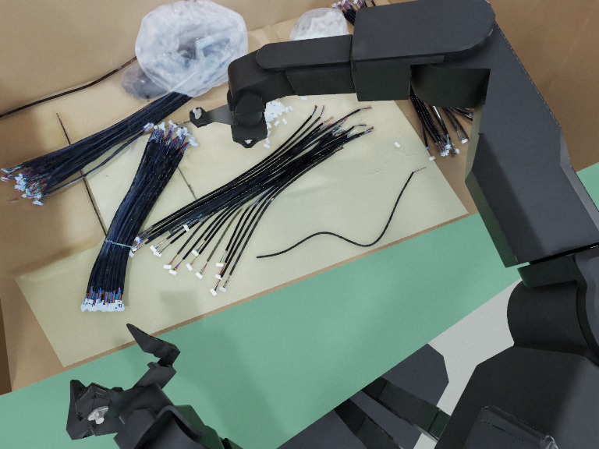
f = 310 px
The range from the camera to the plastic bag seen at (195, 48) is 25.5 inches.
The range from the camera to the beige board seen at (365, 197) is 28.3 inches.
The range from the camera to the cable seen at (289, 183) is 27.4 inches.
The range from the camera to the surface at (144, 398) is 16.3 inches.
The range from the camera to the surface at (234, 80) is 19.9 inches.
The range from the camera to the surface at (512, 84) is 14.1 inches.
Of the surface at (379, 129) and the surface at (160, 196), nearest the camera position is the surface at (160, 196).
